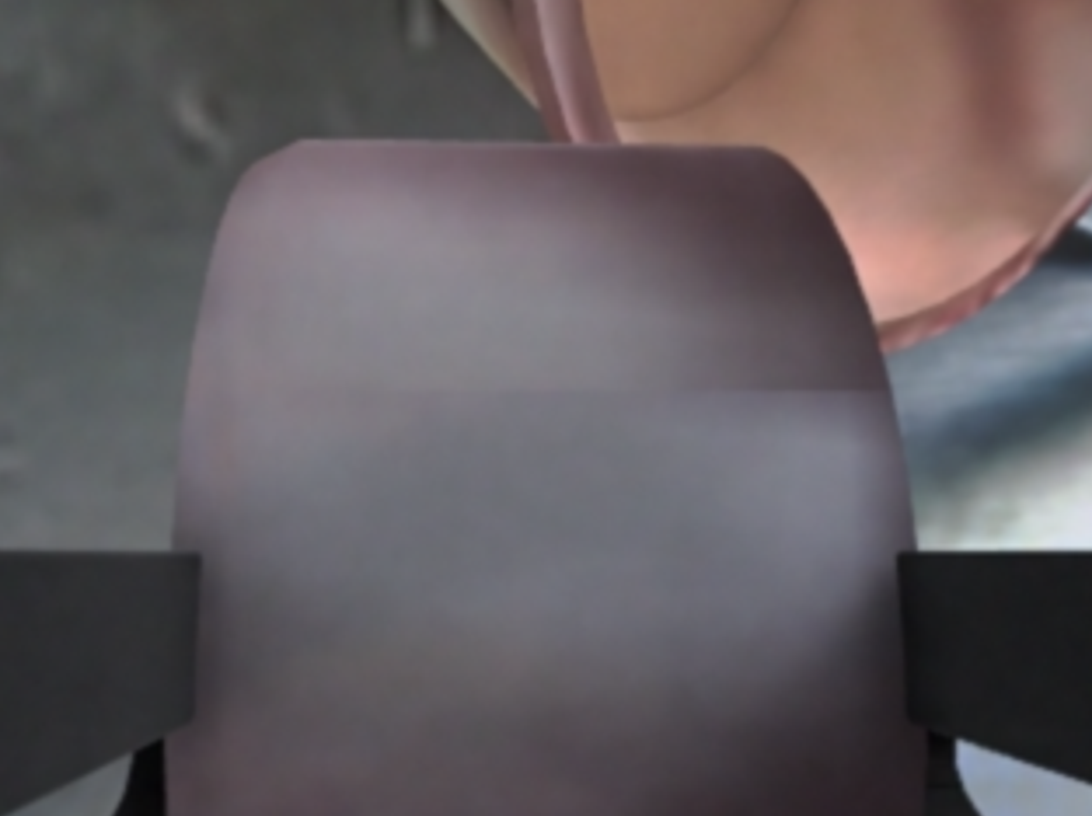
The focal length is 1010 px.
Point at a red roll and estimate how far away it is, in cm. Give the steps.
Pixel: (525, 653)
Edges: (198, 624), (900, 624)
Size in pixels = 900 - 198 = 702 px
True size ≈ 4.1 cm
Depth = focal length * true size / size in pixels = 1010 * 4.1 / 702 = 5.9 cm
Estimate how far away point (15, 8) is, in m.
0.30
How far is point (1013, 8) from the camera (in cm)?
33.6
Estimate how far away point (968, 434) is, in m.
0.39
